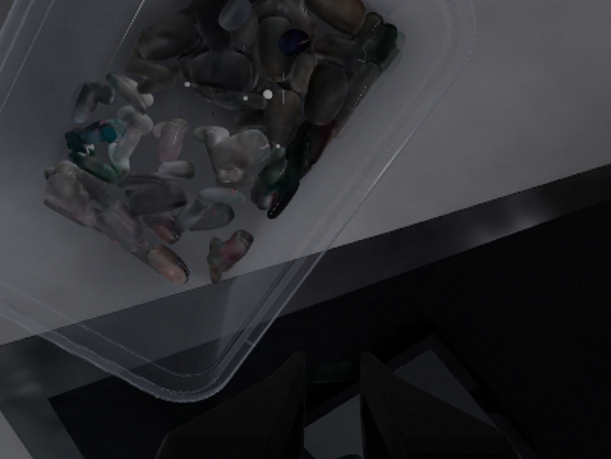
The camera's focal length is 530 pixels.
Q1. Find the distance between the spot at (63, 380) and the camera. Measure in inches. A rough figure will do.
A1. around 10 inches

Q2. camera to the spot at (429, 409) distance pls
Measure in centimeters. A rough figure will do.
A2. around 11 centimeters

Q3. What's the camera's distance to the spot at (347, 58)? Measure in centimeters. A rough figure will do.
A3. around 19 centimeters

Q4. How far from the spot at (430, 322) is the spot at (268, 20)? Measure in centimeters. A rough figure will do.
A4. around 14 centimeters

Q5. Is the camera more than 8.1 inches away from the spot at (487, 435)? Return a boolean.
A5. false

